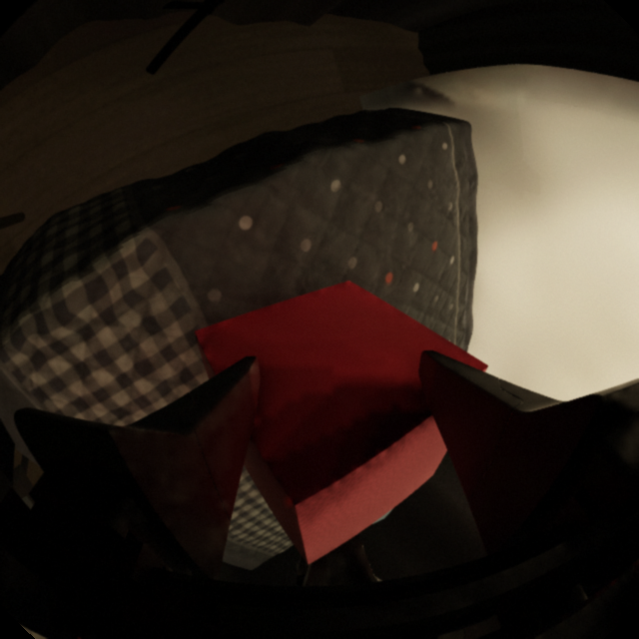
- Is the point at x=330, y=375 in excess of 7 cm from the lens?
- Yes.
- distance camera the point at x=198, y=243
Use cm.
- 15.2 cm.
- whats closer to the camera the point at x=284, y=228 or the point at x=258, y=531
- The point at x=284, y=228.
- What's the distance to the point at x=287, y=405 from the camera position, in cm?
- 10.0 cm.
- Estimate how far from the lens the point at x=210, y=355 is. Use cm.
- 12.3 cm.
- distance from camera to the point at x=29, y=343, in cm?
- 11.0 cm.
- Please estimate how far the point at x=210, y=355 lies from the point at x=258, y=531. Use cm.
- 33.5 cm.
